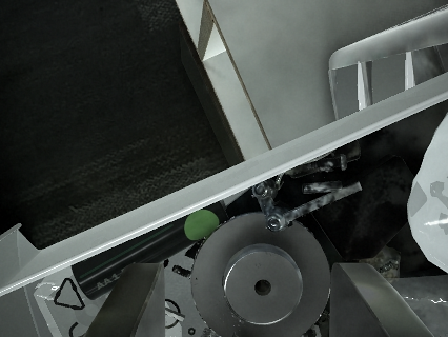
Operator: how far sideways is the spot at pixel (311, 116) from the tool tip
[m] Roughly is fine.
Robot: right 0.04 metres
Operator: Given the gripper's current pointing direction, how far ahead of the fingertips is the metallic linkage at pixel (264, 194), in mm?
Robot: roughly 73 millimetres
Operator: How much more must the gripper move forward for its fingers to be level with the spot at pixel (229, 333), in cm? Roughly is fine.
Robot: roughly 7 centimetres
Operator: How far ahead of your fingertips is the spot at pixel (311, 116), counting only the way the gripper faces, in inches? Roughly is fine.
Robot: roughly 8 inches
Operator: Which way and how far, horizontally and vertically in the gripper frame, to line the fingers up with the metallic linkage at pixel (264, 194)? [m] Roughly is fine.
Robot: right 0.01 metres, then up 0.01 metres
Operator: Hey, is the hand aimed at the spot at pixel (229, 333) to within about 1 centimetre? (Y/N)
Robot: N
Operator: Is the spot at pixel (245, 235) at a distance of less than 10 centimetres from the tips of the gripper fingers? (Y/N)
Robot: Y
